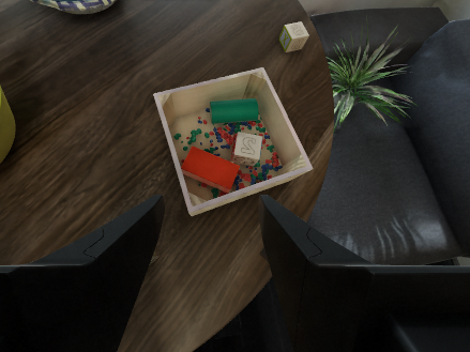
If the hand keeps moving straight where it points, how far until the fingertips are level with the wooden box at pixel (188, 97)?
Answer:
7 inches along the approach axis.
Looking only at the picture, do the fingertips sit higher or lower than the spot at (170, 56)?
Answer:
In the picture, the fingertips appear lower than the spot at (170, 56).
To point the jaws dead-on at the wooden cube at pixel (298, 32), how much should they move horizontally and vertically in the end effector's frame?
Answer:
It's 5 inches right and 5 inches up in the gripper's frame.
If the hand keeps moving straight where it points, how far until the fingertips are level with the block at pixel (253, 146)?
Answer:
6 inches along the approach axis.
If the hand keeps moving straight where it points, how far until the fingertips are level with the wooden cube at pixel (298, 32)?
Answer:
11 inches along the approach axis.
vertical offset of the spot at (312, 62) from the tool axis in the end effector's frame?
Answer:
The up/down offset of the spot at (312, 62) from the tool axis, in the gripper's own frame, is 3 inches up.
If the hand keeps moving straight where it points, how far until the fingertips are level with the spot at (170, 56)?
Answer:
10 inches along the approach axis.
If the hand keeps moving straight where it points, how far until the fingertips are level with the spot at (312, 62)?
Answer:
11 inches along the approach axis.
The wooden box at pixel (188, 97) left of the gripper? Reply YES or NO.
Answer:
YES
